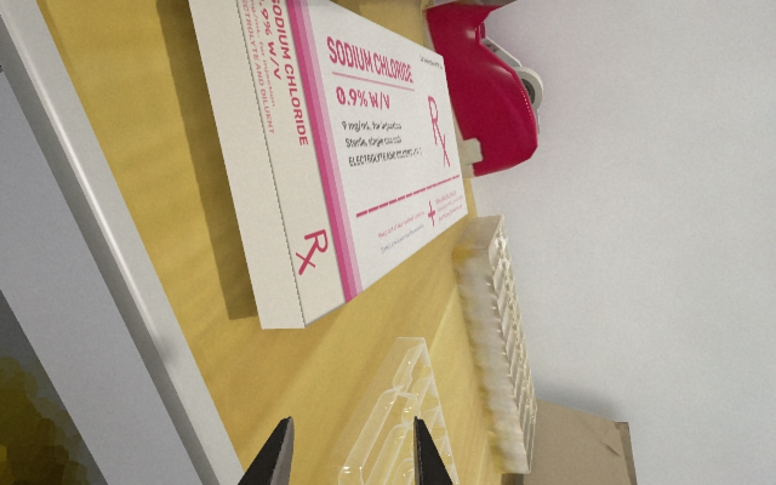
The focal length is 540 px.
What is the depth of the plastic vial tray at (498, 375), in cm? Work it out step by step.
True size ≈ 22.1 cm
Edge pixels: (474, 217), (519, 473)
Size in the image = √((519 - 474)² + (473 - 217)²) = 260 px
Distance = focal length · true size / size in the image = 540 · 22.1 / 260 = 45.9 cm
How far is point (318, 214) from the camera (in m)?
0.174
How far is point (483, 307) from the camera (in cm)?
42.0
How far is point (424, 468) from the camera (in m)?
0.083
